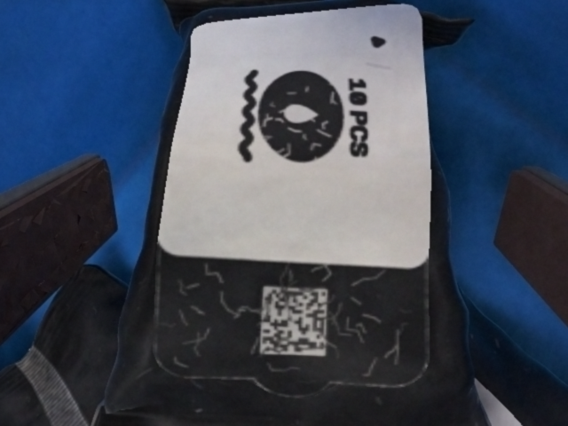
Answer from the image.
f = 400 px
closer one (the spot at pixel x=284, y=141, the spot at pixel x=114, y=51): the spot at pixel x=284, y=141
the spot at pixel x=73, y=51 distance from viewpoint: 4 inches
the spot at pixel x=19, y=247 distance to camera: 3 inches
